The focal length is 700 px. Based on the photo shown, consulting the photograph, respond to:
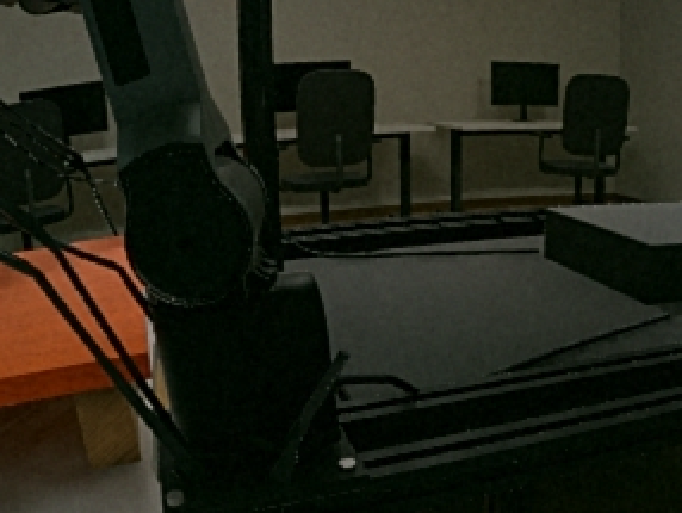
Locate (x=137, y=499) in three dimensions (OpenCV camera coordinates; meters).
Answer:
(-0.144, 0.162, 0.447)

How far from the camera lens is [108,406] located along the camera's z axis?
48.3cm

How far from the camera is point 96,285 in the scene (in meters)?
0.65

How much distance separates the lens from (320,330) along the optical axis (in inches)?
14.29

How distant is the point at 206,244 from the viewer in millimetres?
318

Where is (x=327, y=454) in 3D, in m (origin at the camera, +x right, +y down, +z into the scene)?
(-0.008, 0.109, 0.374)

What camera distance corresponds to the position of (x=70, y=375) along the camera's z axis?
0.45 m

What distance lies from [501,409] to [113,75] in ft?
1.10

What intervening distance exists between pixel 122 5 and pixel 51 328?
307mm

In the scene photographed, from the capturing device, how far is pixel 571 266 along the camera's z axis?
0.85 meters

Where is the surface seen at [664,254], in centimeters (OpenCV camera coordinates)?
(34.4, -1.0, 69.3)

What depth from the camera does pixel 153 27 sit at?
1.037ft

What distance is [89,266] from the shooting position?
731 millimetres

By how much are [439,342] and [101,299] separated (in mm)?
309

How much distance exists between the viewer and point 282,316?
358mm

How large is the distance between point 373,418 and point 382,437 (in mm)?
20
